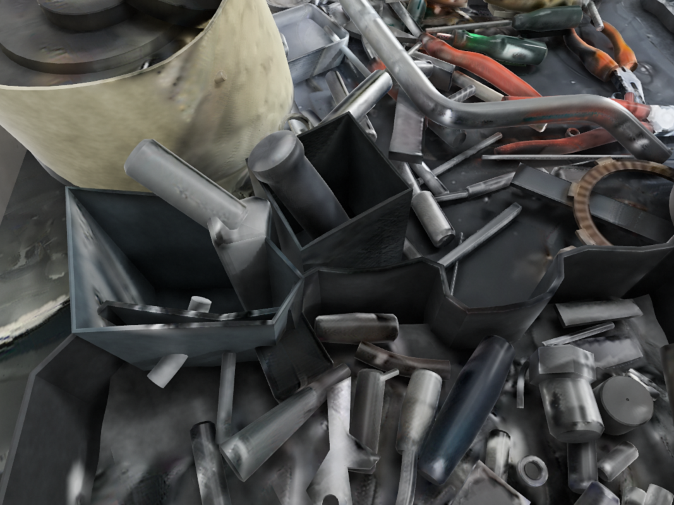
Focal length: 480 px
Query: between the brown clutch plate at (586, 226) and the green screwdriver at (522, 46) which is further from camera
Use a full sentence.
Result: Of the brown clutch plate at (586, 226) and the green screwdriver at (522, 46), the camera is farther from the green screwdriver.
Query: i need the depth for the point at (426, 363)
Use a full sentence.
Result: The depth of the point at (426, 363) is 281 mm.
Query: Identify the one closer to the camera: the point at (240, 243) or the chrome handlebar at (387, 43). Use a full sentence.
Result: Comparing how far the point at (240, 243) and the chrome handlebar at (387, 43) are from the camera, the nearer is the point at (240, 243).
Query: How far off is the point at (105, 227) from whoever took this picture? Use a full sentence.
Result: The point at (105, 227) lies at roughly 311 mm from the camera.
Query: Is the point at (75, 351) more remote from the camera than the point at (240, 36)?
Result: No.
